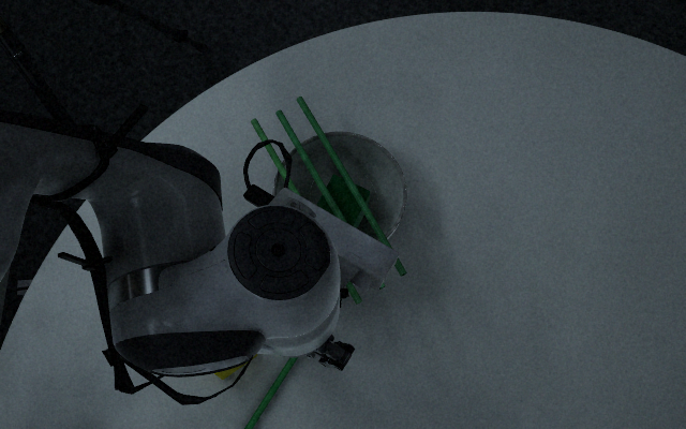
[INFO] farther of the spot at pixel (434, 415) and the spot at pixel (210, 79): The spot at pixel (210, 79)
[INFO] camera-to-green stick near (253, 419) distance: 0.801 m
[INFO] the spot at pixel (115, 70) distance from the green stick near (253, 419): 1.260 m
[INFO] relative depth the spot at pixel (115, 70) wrt the spot at pixel (590, 269): 0.934 m
[INFO] estimated depth of the spot at pixel (27, 33): 1.841 m
[INFO] the spot at pixel (420, 266) distance from viewpoint: 0.872 m
